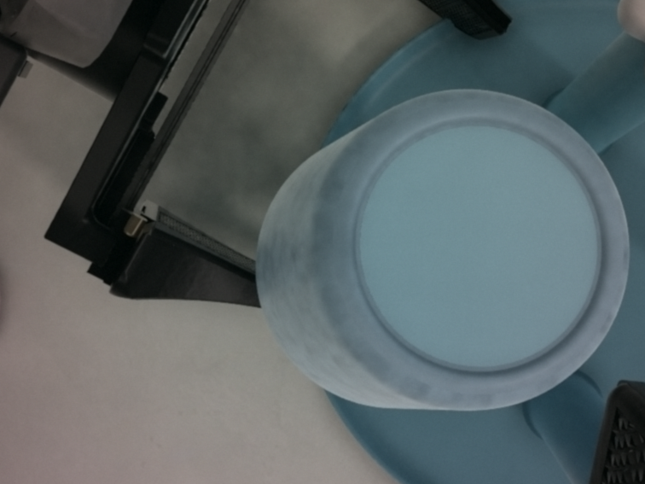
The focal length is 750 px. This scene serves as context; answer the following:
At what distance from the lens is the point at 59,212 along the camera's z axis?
0.22 m

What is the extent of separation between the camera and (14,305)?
0.932 feet

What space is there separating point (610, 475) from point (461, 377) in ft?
0.14

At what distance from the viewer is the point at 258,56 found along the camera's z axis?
27.0cm

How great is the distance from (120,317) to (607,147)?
0.596 feet

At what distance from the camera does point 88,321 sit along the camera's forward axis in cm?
28.0

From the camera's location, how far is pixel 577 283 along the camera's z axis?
0.12 meters

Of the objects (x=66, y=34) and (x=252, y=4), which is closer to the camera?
(x=66, y=34)

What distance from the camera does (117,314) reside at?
0.28 m

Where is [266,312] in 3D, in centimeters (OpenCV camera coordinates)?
(-1.5, 1.8, 19.4)

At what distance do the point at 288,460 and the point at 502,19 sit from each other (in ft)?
0.55

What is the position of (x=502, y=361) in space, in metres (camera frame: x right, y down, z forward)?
(0.029, 0.019, 0.122)

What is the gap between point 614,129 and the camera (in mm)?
191

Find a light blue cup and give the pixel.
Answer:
[424,293]

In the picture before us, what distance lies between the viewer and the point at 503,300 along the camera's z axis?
0.12m

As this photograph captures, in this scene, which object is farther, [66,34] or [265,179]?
[265,179]

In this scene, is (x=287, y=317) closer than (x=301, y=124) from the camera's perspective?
Yes

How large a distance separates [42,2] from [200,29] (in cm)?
13.6
